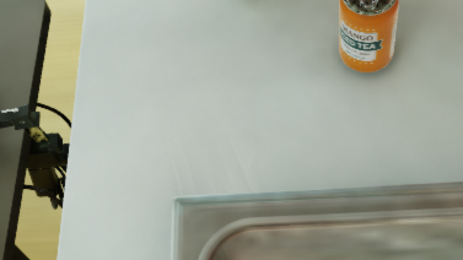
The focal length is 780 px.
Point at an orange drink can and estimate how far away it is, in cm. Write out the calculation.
Position in the image: (370, 47)
Edges: (338, 22), (396, 22)
Apparent size = 396 - 338 = 58 px
Actual size ~ 5.5 cm
Distance = focal length * actual size / apparent size = 780 * 5.5 / 58 = 74.0 cm
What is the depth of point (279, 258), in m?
0.810
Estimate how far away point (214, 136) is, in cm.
80.8
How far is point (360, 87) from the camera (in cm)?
81.5
